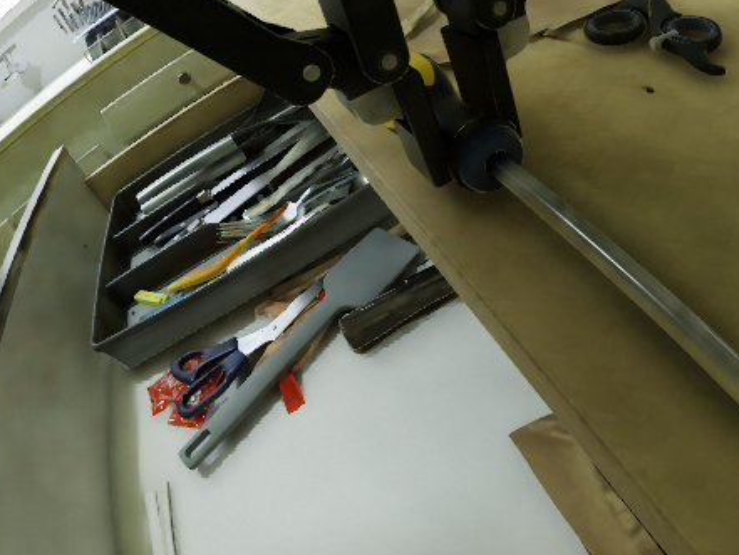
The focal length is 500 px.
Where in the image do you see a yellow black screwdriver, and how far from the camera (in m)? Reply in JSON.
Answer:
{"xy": [480, 136], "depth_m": 0.125}

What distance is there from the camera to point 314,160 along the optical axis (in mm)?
552

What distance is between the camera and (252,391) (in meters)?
0.368

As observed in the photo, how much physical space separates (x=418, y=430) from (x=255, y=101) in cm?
54.1

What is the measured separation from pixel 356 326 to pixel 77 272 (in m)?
0.371

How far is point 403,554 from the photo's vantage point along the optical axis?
0.857ft

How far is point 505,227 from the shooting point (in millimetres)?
132

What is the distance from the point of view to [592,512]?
0.204 metres

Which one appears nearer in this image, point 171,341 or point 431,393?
point 431,393

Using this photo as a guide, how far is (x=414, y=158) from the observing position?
144mm

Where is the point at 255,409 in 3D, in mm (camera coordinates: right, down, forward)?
(-90, 104, 376)

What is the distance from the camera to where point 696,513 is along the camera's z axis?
0.222ft

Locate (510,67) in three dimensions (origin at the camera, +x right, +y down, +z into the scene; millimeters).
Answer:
(58, -87, 189)

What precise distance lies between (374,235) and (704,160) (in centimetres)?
33.1

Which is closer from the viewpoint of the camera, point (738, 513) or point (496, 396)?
point (738, 513)

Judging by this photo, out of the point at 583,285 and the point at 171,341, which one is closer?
the point at 583,285

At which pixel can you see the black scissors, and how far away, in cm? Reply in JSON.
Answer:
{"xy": [664, 27], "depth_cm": 15.7}

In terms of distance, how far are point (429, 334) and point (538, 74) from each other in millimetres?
220

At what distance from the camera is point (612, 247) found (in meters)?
0.098
